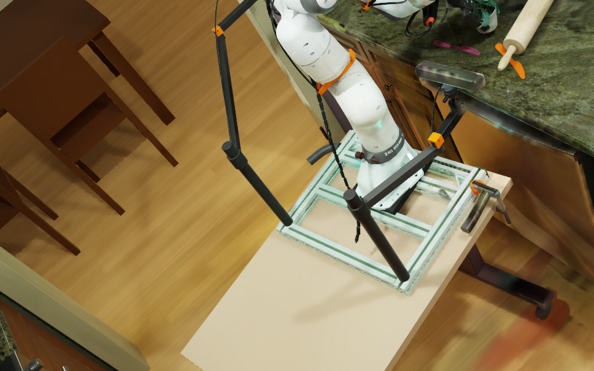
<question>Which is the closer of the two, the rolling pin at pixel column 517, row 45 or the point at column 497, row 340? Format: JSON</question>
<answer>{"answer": "rolling pin at pixel column 517, row 45"}</answer>
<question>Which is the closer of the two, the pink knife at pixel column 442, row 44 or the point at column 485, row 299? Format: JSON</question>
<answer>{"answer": "pink knife at pixel column 442, row 44"}</answer>
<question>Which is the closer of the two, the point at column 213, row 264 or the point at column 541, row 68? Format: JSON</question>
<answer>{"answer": "point at column 541, row 68"}</answer>
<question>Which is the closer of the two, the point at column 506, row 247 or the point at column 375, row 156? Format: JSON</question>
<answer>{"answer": "point at column 375, row 156"}</answer>
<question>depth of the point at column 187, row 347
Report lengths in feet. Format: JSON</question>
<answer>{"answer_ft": 7.1}</answer>
